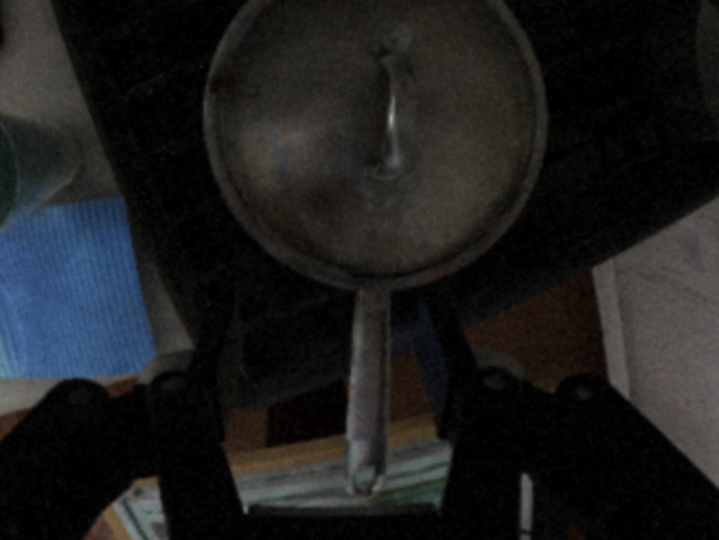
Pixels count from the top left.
More than 20 cm between the camera and the large silver pot at <358, 444>? Format: JSON
=> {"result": true}
Tell me how far it is between the silver lid at <375, 117> and the small silver pot at <711, 27>. Give it in centimetres. Format: JSON
=> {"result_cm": 37.4}
Please verify whether the lens is less than 18 cm from the surface at <128, 71>. Format: JSON
=> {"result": false}
